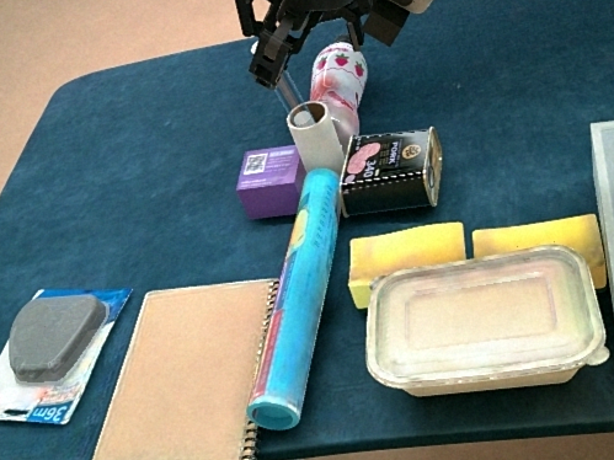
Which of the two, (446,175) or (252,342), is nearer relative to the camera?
(252,342)

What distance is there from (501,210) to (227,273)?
293 millimetres

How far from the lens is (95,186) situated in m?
1.053

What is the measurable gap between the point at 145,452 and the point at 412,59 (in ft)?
2.002

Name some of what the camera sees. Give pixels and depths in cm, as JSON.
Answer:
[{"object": "clear tube", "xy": [303, 113], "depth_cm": 82.8}, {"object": "colourful cylinder", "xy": [275, 394], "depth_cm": 67.3}]

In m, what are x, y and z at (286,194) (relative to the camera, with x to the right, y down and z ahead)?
(-0.023, -0.038, 0.878)

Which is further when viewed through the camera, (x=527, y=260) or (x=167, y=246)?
(x=167, y=246)

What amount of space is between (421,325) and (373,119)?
0.384m

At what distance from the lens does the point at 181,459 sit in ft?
2.273

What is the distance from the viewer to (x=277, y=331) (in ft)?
2.373

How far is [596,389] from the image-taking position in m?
0.643

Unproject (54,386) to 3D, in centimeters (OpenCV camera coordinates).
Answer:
(-25.3, 15.8, 81.1)

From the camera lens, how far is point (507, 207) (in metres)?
0.816

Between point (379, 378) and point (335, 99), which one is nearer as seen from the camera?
point (379, 378)

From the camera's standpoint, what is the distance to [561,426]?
631 mm

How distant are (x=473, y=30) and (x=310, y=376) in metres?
0.560

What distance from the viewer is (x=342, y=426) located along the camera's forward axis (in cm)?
68.5

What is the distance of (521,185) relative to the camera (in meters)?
0.833
